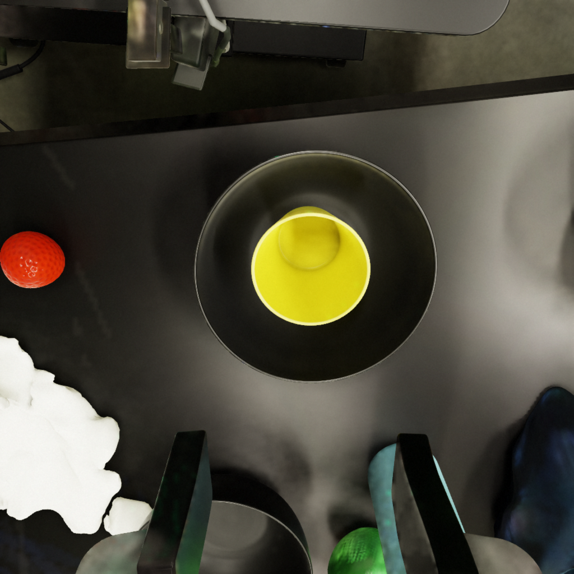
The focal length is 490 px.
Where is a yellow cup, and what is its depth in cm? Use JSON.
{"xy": [319, 277], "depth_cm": 39.7}
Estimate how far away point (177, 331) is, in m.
0.44
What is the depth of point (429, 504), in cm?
10.0
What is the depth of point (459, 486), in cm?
49.3
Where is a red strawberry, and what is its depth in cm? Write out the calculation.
Position in the image: (36, 260)
Endpoints: (32, 231), (32, 287)
Size in pixels = 287 − 231 = 56 px
Physical size ≈ 4.4 cm
Distance = focal length × physical size / size in pixels = 490 × 4.4 / 56 = 38.5 cm
